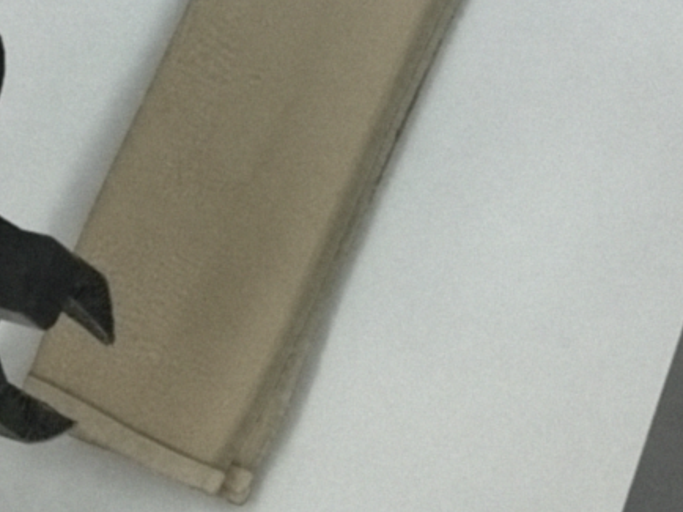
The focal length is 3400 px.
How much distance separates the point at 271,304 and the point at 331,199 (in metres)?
0.083

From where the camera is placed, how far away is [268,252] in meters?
2.255

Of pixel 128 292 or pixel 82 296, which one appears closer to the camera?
pixel 82 296

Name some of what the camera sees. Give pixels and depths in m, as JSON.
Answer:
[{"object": "long brown towel", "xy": [192, 244], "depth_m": 2.247}]

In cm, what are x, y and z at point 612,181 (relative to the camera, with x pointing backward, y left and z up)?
(-229.2, -18.3, 5.0)

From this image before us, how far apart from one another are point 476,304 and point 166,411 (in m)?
0.221

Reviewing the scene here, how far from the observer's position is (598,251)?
2.282m

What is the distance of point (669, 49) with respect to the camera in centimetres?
231.2

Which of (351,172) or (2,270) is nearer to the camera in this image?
(2,270)

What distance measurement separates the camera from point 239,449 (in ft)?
7.301

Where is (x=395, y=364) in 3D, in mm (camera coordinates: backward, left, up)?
(-2262, -36, -72)

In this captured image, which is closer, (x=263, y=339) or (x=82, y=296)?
(x=82, y=296)

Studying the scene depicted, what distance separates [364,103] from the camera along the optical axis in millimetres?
2282

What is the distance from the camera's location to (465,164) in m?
2.292

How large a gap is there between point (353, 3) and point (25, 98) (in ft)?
0.756

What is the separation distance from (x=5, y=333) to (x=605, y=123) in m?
0.428

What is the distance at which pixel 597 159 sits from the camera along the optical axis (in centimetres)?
229.5

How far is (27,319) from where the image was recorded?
1.882 metres
